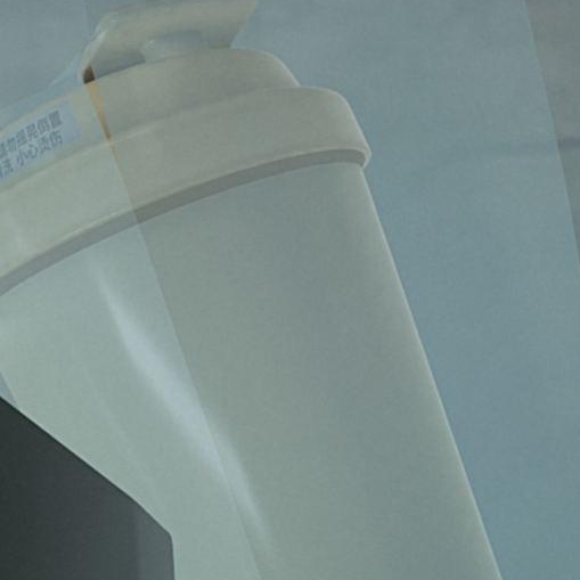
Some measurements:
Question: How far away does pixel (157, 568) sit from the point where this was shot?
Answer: 2.5 inches

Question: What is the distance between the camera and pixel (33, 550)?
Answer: 1.4 inches

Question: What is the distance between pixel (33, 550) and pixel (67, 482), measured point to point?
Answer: 0.2 inches

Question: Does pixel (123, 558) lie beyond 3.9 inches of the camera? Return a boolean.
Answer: false

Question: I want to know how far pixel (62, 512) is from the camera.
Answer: 1.6 inches

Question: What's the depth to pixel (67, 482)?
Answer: 1.6 inches

